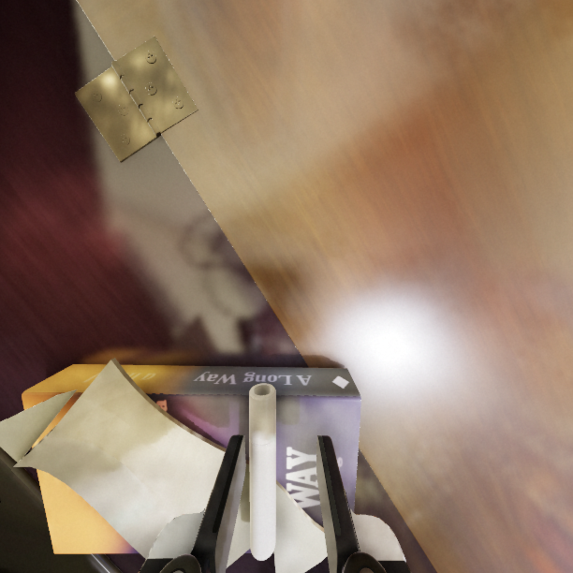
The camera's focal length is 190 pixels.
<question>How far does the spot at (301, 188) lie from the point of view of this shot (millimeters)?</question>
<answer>121</answer>
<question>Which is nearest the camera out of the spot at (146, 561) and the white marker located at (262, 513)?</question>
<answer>spot at (146, 561)</answer>
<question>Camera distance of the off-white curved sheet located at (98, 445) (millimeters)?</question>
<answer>78</answer>
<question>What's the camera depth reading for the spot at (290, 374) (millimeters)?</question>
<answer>122</answer>
